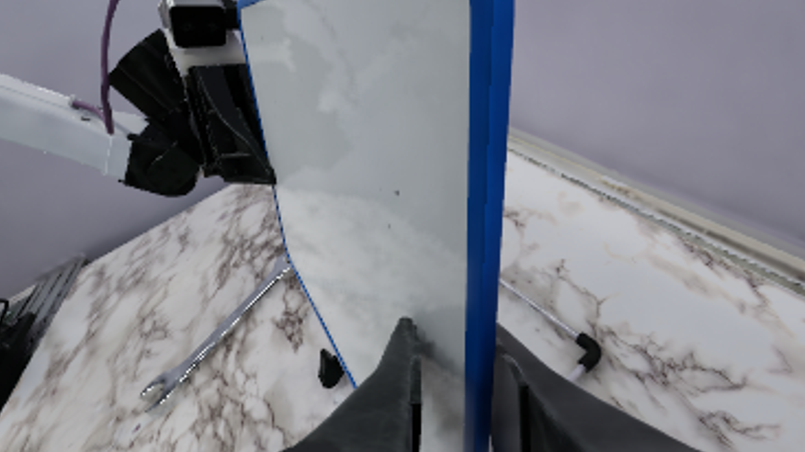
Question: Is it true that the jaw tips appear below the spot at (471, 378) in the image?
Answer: No.

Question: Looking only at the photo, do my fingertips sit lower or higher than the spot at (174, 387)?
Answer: The fingertips are higher in the photo.

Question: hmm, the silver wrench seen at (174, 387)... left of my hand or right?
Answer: The silver wrench seen at (174, 387) lies to the gripper's left.

